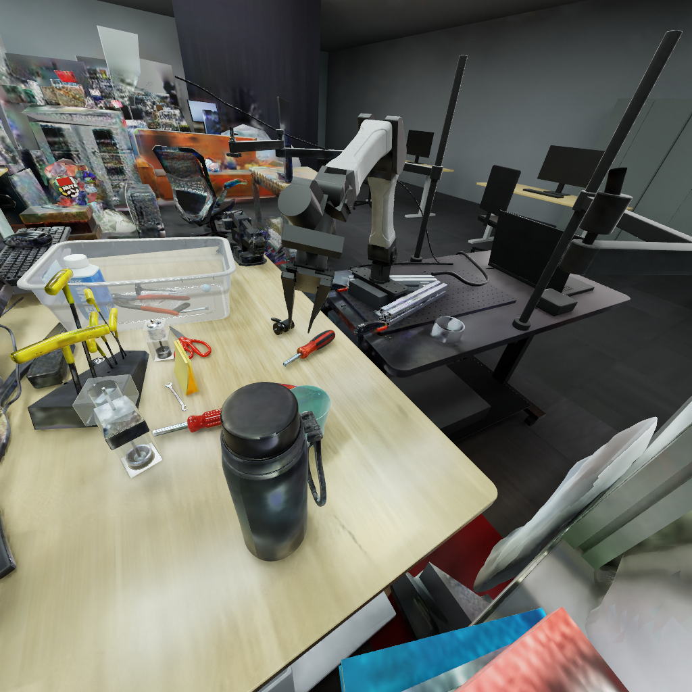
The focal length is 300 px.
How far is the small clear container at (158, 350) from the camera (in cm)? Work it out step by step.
True size ≈ 9.2 cm
Edge pixels: (152, 319), (164, 360)
Size in the image = sqrt((164 - 152)^2 + (360 - 319)^2) = 43 px
Depth = focal length * true size / size in the image = 300 * 9.2 / 43 = 64.2 cm
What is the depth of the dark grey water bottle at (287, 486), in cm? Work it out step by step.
True size ≈ 9.1 cm
Edge pixels: (231, 497), (324, 479)
Size in the image = sqrt((324 - 231)^2 + (497 - 479)^2) = 95 px
Depth = focal length * true size / size in the image = 300 * 9.1 / 95 = 28.7 cm
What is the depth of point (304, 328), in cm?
78.5
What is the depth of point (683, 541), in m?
0.336
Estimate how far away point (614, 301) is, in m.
1.201
